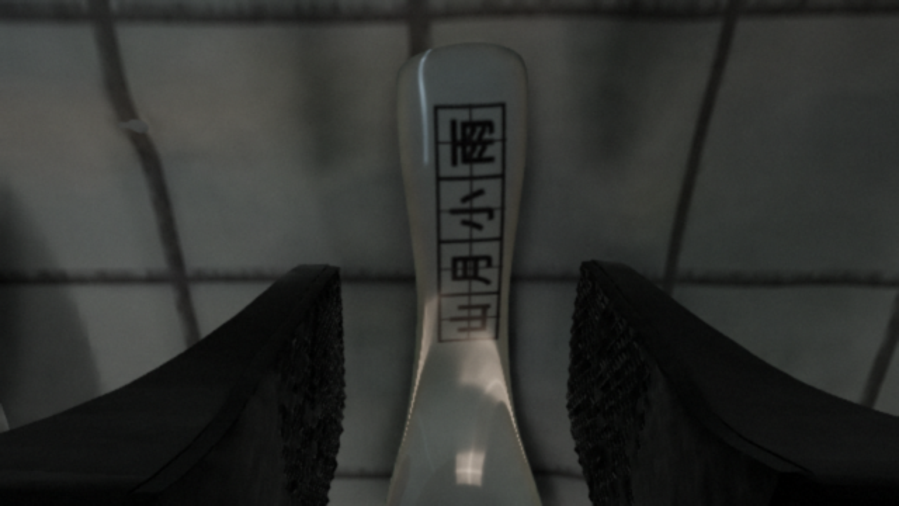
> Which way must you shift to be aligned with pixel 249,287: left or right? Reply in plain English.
It's left for pixel 249,287.
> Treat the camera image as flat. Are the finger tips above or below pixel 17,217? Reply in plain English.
In the camera image, the finger tips are below pixel 17,217.
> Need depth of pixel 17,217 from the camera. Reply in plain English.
About 133 mm.
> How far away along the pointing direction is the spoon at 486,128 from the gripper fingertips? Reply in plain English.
6 mm in the pointing direction.
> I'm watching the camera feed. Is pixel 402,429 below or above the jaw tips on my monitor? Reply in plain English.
Pixel 402,429 appears below the jaw tips in the photo.
